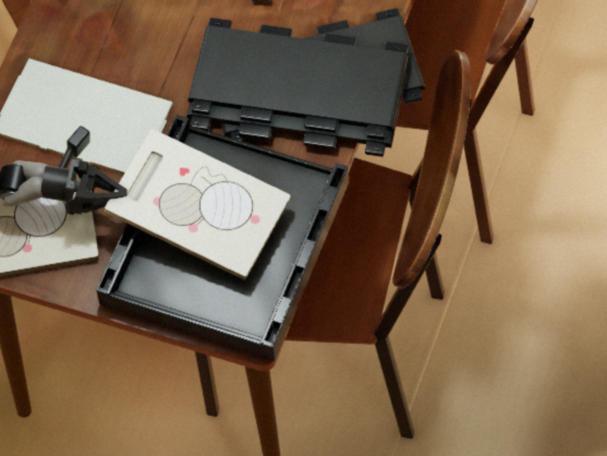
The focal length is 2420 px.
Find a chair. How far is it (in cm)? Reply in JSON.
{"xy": [355, 228], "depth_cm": 459.2}
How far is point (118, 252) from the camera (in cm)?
420.0
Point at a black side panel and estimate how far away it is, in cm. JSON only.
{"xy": [334, 92], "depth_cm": 433.3}
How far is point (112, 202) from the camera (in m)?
4.19
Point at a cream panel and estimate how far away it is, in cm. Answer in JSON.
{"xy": [189, 202], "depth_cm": 420.0}
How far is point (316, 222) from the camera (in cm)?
422.1
